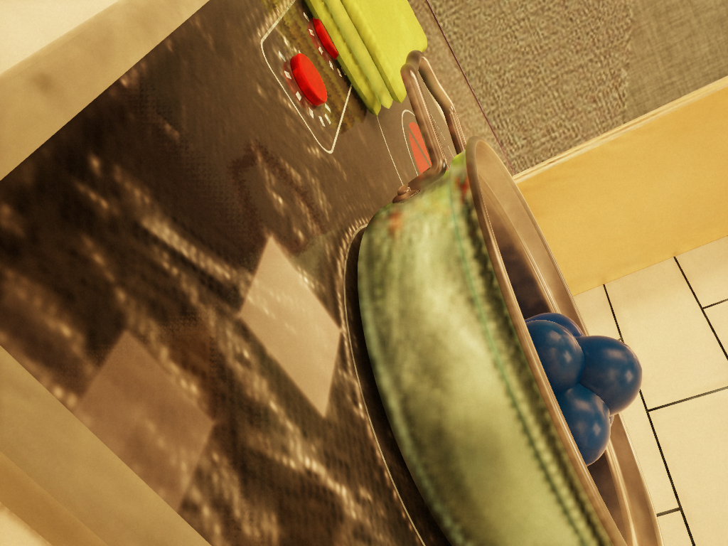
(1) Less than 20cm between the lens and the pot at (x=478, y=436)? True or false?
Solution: True.
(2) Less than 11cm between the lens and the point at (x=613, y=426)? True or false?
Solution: False.
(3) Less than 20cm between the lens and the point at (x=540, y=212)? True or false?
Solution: False.
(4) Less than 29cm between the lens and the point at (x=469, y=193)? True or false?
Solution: True.
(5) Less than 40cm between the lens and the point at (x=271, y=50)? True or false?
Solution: True.
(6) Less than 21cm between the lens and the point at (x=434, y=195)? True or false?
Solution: True.
